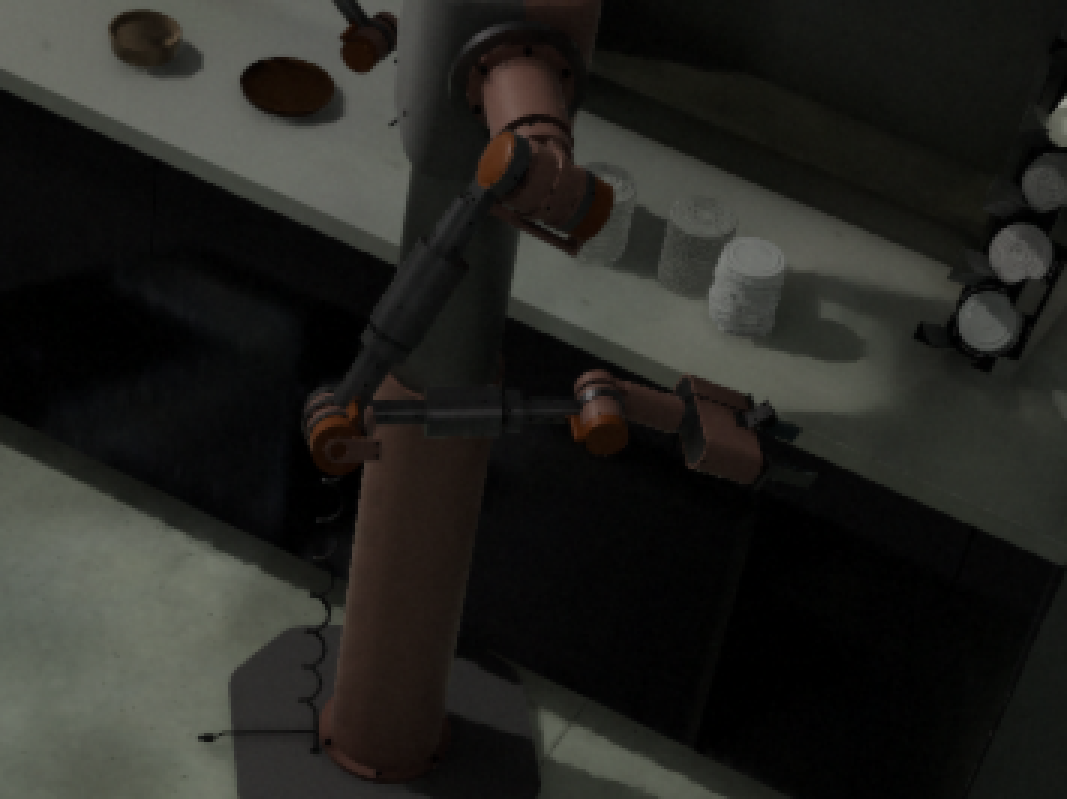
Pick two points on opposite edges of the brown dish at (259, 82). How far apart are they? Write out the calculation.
True size: about 14.3 cm
Edges: (240, 87), (333, 87)
Size in pixels = 333 - 240 = 93 px
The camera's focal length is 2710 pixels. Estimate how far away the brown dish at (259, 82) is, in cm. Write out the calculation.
Depth = focal length * true size / size in pixels = 2710 * 14.3 / 93 = 416.7 cm
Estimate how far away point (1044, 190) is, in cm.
386.4
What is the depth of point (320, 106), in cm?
411.6
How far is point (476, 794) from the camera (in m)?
4.260
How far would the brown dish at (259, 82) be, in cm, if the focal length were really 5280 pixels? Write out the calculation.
Depth = focal length * true size / size in pixels = 5280 * 14.3 / 93 = 811.9 cm
